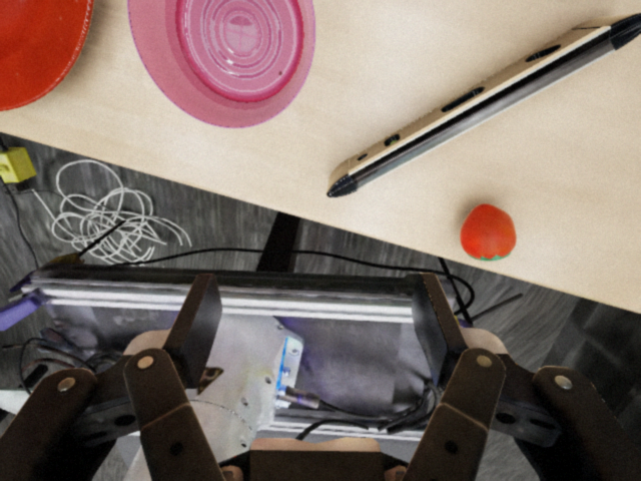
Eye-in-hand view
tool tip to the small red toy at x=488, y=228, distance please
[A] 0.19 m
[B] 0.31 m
A
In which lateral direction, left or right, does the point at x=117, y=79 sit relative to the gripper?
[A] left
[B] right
A
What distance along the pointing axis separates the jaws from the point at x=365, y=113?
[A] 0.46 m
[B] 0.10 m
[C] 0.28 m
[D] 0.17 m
D
